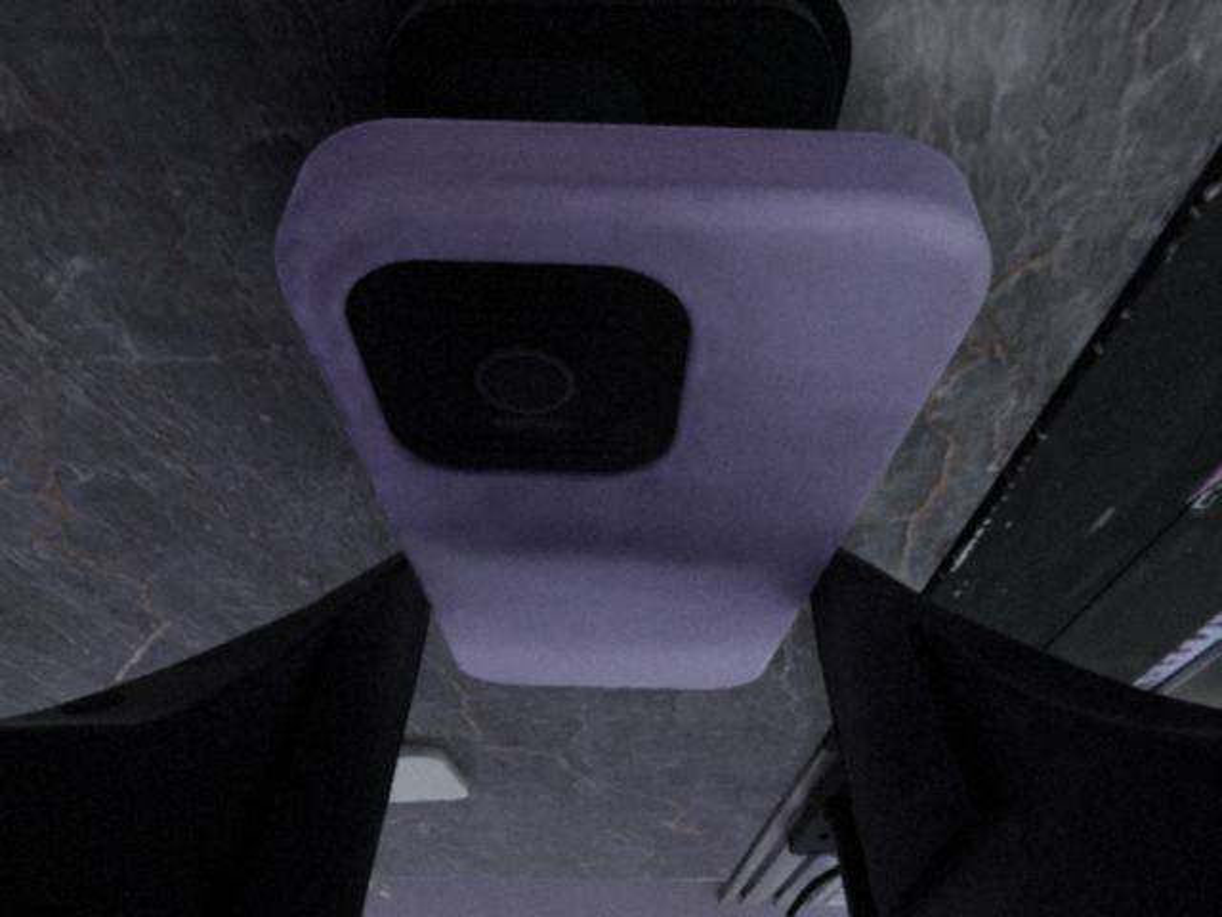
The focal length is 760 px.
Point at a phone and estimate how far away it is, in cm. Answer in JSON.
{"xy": [556, 480], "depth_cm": 10.7}
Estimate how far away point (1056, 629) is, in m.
0.302
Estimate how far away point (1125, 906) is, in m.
0.063
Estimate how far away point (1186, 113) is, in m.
0.151
